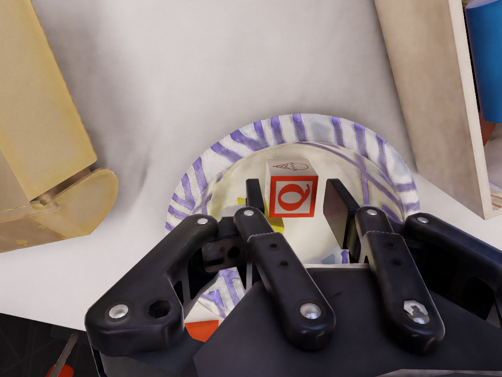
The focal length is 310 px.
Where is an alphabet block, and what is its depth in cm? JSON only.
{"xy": [296, 175], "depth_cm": 17.1}
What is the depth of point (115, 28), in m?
0.165
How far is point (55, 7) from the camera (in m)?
0.160
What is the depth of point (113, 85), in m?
0.177
